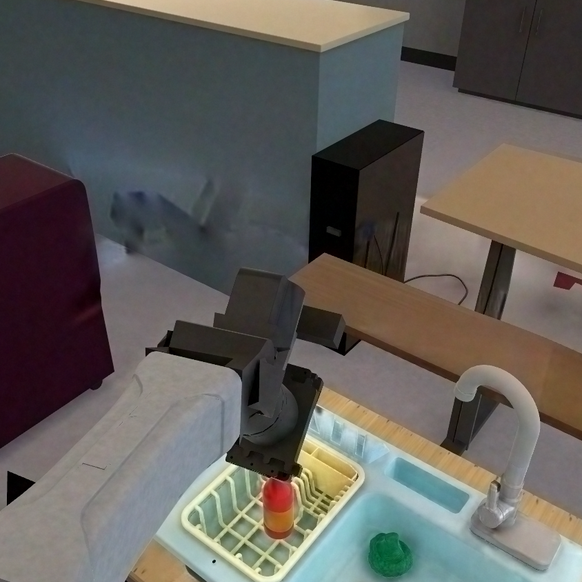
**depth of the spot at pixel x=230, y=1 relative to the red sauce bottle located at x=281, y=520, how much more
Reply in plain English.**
It's 58.3 inches deeper.

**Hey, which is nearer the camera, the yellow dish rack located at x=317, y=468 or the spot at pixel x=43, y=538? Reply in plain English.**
The spot at pixel x=43, y=538 is nearer the lens.

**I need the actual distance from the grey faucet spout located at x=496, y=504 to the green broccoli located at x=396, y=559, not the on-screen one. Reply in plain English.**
Estimated: 4.9 inches.

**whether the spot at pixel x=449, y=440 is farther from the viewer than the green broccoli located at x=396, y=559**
Yes

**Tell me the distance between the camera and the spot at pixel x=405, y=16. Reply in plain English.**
The spot at pixel x=405, y=16 sits about 80.1 inches away.

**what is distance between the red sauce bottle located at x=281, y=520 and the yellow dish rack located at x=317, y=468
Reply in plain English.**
Roughly 3.9 inches in a straight line.

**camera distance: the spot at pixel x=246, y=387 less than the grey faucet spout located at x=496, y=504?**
Yes

